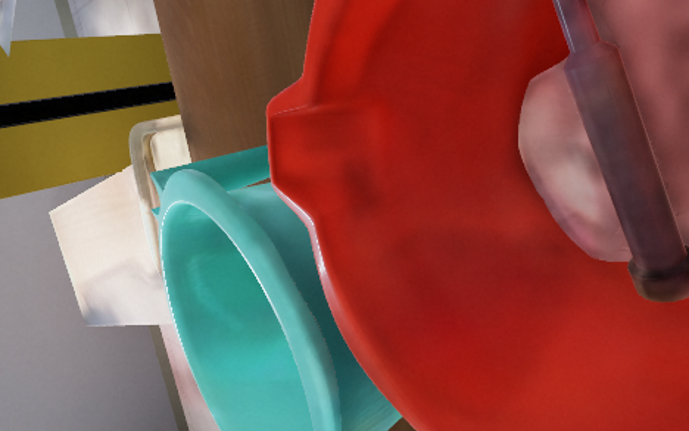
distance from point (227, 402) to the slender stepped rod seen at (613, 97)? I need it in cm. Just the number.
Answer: 19.3
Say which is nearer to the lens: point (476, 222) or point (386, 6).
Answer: point (386, 6)
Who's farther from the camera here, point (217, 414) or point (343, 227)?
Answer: point (217, 414)
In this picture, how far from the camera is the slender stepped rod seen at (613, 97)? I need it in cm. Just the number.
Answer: 11.3
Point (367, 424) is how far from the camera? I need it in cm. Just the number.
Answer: 15.3
